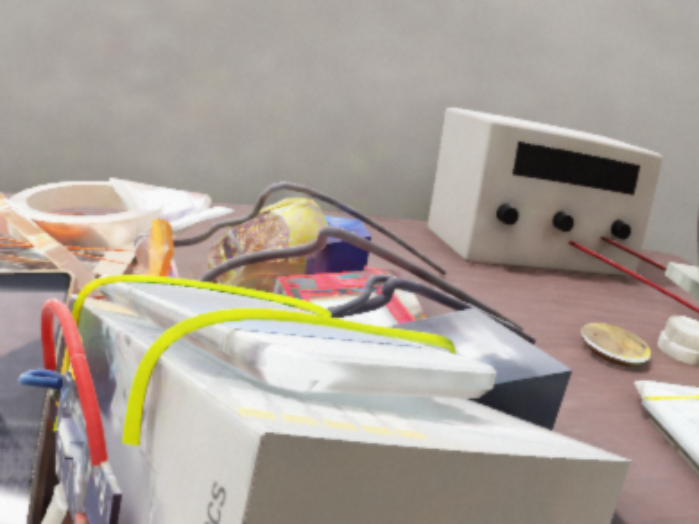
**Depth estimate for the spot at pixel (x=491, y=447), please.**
11.8 cm

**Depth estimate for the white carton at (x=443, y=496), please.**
10.7 cm

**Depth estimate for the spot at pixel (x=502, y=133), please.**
52.3 cm

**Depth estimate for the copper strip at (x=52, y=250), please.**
28.8 cm

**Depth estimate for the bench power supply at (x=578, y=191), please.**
55.7 cm

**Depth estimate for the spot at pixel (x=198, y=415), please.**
9.9 cm

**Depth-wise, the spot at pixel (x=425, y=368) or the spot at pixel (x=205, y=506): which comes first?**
the spot at pixel (x=205, y=506)

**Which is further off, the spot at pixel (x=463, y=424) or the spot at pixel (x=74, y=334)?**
the spot at pixel (x=463, y=424)

